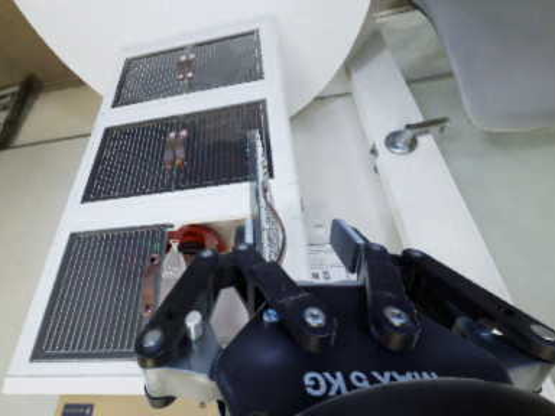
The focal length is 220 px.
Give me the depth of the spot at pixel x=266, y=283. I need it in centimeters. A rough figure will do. 9 centimeters.
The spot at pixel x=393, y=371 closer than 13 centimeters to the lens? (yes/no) Yes.
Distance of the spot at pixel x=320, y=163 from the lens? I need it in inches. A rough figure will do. 36 inches.
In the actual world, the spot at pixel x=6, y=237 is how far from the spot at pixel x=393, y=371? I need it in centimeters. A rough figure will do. 147 centimeters.
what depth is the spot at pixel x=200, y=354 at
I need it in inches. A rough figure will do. 3 inches.
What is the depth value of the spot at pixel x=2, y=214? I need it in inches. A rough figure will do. 35 inches.
